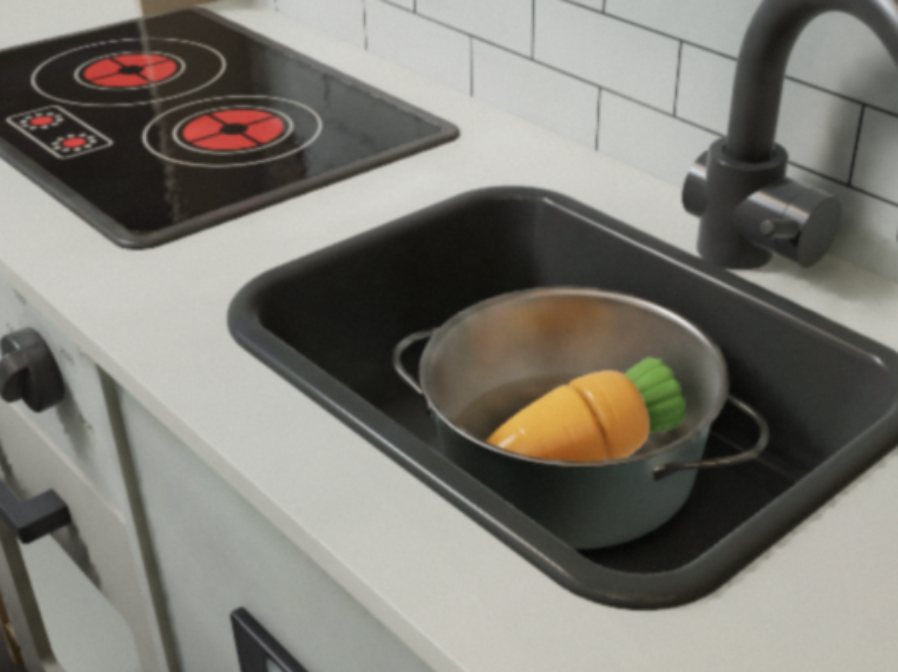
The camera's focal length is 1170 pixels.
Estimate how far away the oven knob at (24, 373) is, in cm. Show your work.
Real span: about 3.9 cm
Endpoints: (9, 333), (40, 412)
Span in pixels = sqrt((40 - 9)^2 + (412 - 333)^2) = 85 px
Distance from the camera = focal length * real span / span in pixels = 1170 * 3.9 / 85 = 53.7 cm
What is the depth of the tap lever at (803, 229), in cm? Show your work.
Real span: about 3.3 cm
Endpoints: (777, 252), (839, 201)
Span in pixels = sqrt((839 - 777)^2 + (252 - 201)^2) = 80 px
Distance from the camera = focal length * real span / span in pixels = 1170 * 3.3 / 80 = 48.3 cm
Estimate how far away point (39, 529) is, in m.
0.61
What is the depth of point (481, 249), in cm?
55.6
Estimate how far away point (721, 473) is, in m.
0.48
